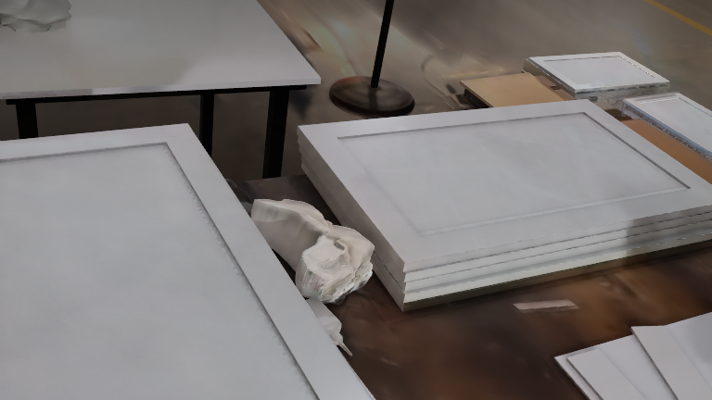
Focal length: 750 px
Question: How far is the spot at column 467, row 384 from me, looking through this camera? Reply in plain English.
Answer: The camera is 37.1 inches from the spot at column 467, row 384.

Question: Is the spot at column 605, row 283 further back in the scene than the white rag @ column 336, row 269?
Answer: Yes

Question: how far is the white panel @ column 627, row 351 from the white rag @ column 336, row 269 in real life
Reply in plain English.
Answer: They're about 16.4 inches apart.

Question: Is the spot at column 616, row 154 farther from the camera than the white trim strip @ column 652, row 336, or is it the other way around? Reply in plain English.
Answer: The spot at column 616, row 154, it's more distant.

